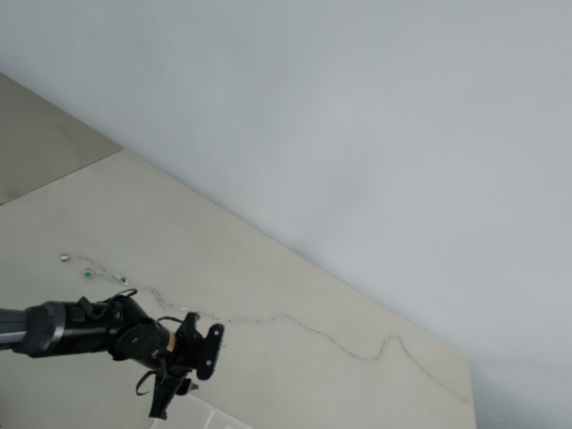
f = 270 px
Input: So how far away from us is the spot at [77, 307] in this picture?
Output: 301 mm
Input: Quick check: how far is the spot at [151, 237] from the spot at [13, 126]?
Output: 615 mm
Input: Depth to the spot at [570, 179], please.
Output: 525 mm
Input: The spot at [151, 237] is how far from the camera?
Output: 805 mm
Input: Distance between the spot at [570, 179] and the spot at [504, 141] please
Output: 142 mm
